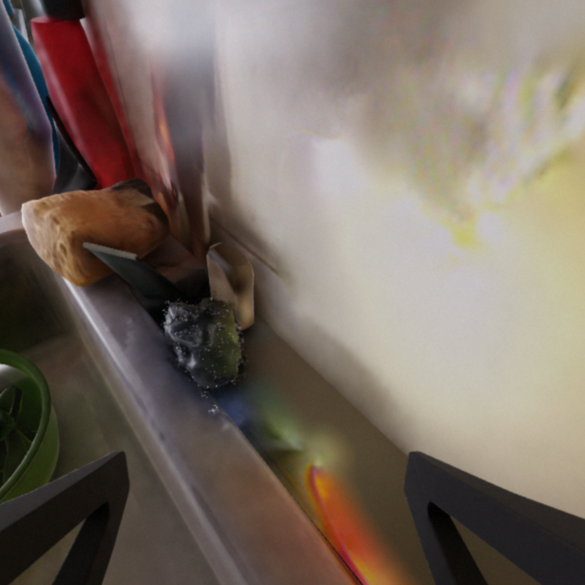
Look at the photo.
Along its own axes, the gripper should go toward the golden-brown sponge at (128, 221) by 101 millimetres to the left and 67 millimetres up.
Seen from the wrist camera, the red bottle at (66, 38) sits off the gripper axis vertically, at 200 millimetres up.
The off-center distance of the red bottle at (66, 38) from the gripper centerline is 150 millimetres to the left.
Seen from the wrist camera, the dark steel wool scrubber at (217, 341) is offset from the fingertips by 27 millimetres to the left.
The lateral correction needed for point (336, 0) is to the right.
Relative to the gripper's fingertips, point (274, 304) is positioned 9 millimetres to the right, 11 millimetres up and 162 millimetres forward.
From the hand camera's perspective, point (273, 267) is offset from the gripper centerline by 39 millimetres up.
The along-axis distance from the fingertips to the golden-brown sponge at (128, 221) works out to 203 millimetres.
